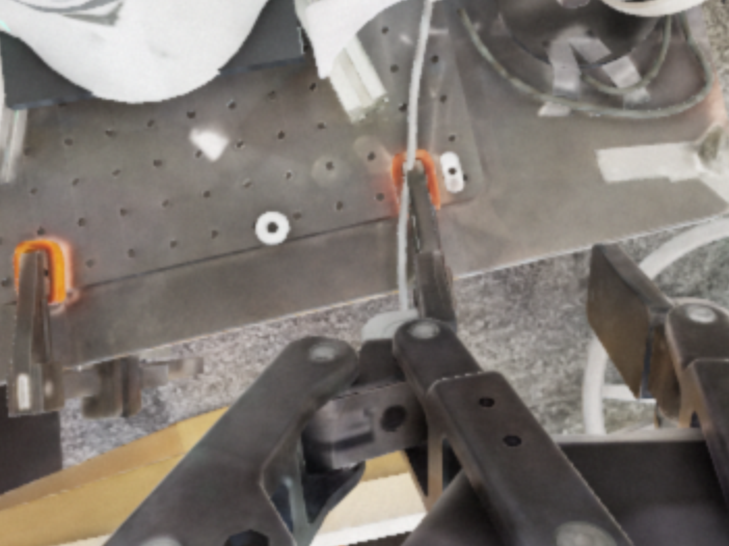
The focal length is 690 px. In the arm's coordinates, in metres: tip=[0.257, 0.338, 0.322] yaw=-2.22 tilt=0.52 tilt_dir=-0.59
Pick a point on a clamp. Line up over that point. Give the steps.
Clamp: at (28, 385)
Going straight down, the gripper lands at: (449, 309)
Error right in the image ≈ -0.233 m
Error up in the image ≈ -0.032 m
Image right, in the arm's axes = (cos(yaw), sin(yaw)) = (cos(-2.22), sin(-2.22)) = (-0.605, -0.797)
Image up, in the arm's axes = (-sin(yaw), cos(yaw)) = (0.797, -0.605)
Move = error right × image right + error up × image up = -0.233 × (-0.605, -0.797) + (-0.032) × (0.797, -0.605) = (0.115, 0.205) m
Target = tip + move = (0.257, 0.338) + (0.115, 0.205) = (0.372, 0.543) m
Length of the move = √(0.115² + 0.205²) = 0.235 m
Already lined up (within 0.02 m)? 0.235 ≥ 0.02, so no
